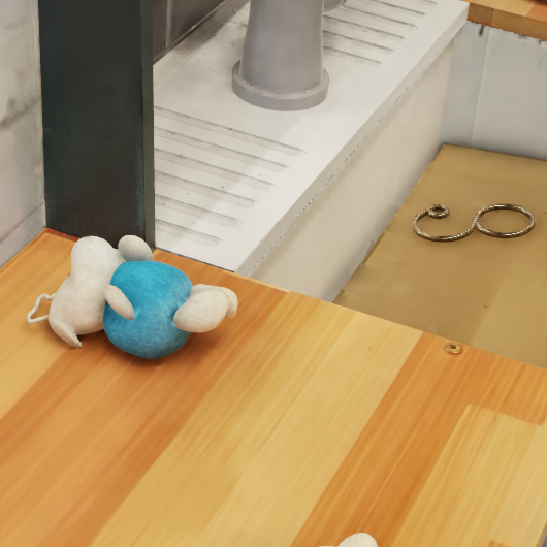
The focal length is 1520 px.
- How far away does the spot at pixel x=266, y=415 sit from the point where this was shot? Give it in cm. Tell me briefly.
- Approximately 57 cm.
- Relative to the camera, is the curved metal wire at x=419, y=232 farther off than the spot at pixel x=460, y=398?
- Yep.
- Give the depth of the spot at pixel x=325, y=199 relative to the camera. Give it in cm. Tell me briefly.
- The depth is 77 cm.
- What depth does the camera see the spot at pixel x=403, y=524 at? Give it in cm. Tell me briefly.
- About 53 cm.
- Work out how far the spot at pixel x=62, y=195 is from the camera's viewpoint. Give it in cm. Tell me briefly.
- Approximately 65 cm.
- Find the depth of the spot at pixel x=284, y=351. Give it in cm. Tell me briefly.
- Depth: 60 cm.
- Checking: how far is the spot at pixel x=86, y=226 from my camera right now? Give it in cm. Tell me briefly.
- 65 cm.
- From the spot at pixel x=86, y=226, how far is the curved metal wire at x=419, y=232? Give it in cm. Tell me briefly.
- I get 26 cm.
